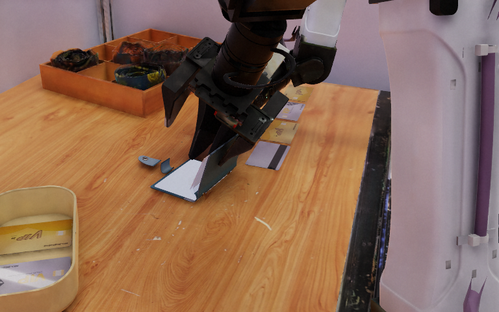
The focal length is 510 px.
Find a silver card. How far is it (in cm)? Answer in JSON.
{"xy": [265, 149], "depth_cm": 84.1}
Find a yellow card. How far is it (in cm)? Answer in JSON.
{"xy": [30, 240], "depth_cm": 60.2}
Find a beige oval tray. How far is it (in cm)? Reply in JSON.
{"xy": [60, 197], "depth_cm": 64.3}
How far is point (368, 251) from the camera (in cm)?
64.6
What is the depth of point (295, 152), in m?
0.842
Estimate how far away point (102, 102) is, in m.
0.965
